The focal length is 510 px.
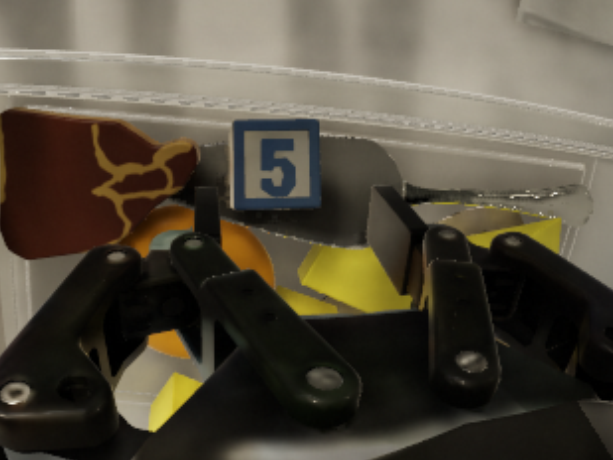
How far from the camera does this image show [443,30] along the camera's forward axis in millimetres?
199

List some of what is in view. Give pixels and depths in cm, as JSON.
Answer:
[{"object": "toy steak", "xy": [88, 183], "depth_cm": 17.5}, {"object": "block", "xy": [276, 169], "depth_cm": 16.7}]

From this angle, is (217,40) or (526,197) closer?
(217,40)

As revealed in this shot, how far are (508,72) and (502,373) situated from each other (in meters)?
0.167

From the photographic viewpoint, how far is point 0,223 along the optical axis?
17.9 cm

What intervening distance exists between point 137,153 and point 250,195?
45mm

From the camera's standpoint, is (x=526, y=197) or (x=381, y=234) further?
(x=526, y=197)

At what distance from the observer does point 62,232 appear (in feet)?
0.598

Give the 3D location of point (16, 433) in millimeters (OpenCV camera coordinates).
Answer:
(-43, 33, 66)

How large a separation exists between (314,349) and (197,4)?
5.77 inches

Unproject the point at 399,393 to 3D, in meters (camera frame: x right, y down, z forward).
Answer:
(0.016, 0.028, 0.083)

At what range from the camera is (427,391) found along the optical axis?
3.29 inches

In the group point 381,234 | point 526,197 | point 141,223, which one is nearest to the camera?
point 381,234

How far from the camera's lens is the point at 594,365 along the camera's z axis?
0.093m

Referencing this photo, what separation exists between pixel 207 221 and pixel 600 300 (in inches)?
4.07

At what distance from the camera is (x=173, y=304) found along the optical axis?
0.118 metres

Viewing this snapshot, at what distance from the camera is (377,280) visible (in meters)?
0.216

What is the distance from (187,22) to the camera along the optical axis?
0.177m
